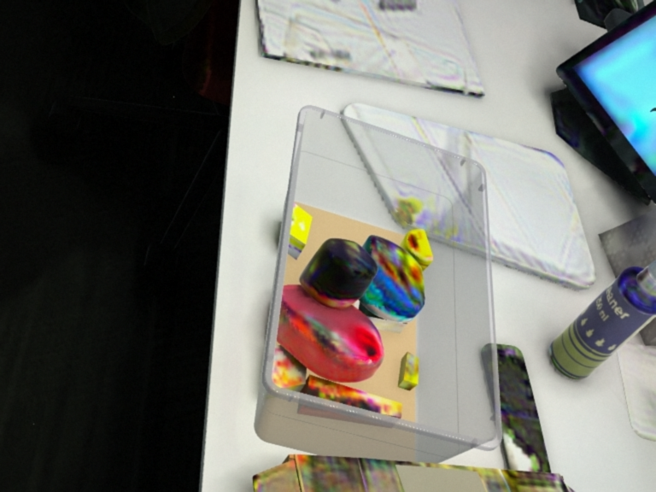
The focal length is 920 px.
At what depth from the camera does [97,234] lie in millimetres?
1769

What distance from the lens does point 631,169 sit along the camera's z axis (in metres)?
1.13

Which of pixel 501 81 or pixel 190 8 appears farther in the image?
pixel 190 8

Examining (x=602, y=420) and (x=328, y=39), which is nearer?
(x=602, y=420)

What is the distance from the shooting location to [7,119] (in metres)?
1.86

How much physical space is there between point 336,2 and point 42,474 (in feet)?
2.82

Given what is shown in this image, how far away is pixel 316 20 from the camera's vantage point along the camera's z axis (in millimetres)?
1163

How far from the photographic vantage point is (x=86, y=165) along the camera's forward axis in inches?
73.31

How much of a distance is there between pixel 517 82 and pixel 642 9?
0.600 ft

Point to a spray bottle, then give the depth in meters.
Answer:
(587, 340), 0.915 meters

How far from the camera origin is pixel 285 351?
2.714 ft

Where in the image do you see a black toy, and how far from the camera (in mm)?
[337,273], 830 mm

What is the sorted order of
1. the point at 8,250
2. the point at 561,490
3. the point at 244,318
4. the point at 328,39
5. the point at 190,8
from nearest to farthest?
the point at 561,490 → the point at 244,318 → the point at 328,39 → the point at 190,8 → the point at 8,250

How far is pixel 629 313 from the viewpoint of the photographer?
0.87 m

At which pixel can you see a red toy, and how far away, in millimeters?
(339,350), 786 millimeters

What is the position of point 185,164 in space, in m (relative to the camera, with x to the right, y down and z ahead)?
(-0.303, -0.174, 1.961)

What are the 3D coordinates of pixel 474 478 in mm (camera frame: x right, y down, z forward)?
(124, 196, 776)

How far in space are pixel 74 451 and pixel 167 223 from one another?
20.70 inches

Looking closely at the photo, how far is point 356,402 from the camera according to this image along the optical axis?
813 mm

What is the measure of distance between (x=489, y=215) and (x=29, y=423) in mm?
865
